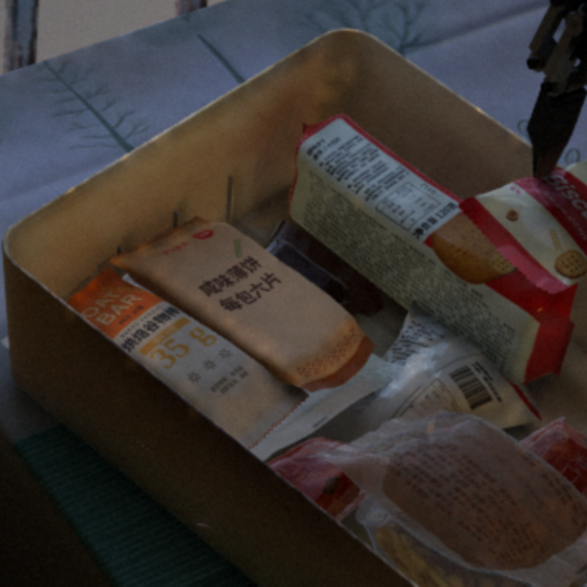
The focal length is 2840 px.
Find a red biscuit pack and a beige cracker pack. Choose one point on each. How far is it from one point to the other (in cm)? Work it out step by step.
Red biscuit pack: pixel (402, 215), depth ≈ 139.1 cm
Beige cracker pack: pixel (210, 260), depth ≈ 137.8 cm
Gap in the image plane ≈ 9.6 cm
Depth gap = 139.1 - 137.8 = 1.3 cm
Distance = √(gap in the image plane² + depth gap²) = √(9.6² + 1.3²) = 9.7 cm
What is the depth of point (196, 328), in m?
1.337
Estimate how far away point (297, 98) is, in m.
1.450
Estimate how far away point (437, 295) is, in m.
1.392
